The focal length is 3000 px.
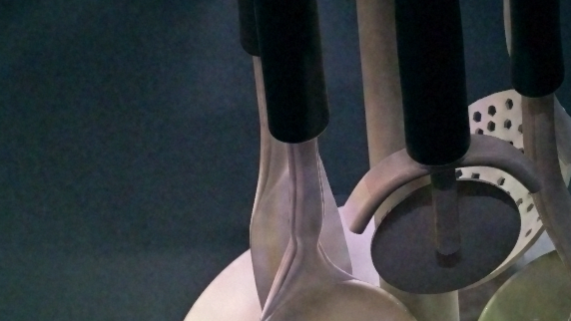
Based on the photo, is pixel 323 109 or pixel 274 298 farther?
pixel 274 298

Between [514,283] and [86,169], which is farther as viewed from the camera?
[86,169]

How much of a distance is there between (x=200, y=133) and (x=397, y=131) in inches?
6.98

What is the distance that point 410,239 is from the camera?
2.333ft

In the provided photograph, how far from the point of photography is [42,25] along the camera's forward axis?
93.5 centimetres

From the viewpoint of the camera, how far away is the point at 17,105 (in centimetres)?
90.9

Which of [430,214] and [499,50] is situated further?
[499,50]

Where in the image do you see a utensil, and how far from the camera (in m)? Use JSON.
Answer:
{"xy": [471, 226], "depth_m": 0.713}

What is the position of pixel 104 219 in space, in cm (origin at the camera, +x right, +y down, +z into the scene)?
(-5.2, 1.7, 86.9)

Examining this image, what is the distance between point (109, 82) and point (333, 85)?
0.069 metres

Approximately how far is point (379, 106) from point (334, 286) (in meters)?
0.063

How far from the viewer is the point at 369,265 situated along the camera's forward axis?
82.4 cm

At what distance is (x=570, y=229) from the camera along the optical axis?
0.734 meters

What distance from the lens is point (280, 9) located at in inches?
26.41

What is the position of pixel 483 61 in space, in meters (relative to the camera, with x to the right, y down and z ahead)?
(0.060, -0.030, 0.904)

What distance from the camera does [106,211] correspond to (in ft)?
2.859

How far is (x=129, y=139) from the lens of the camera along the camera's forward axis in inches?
35.17

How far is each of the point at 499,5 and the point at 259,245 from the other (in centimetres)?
18.8
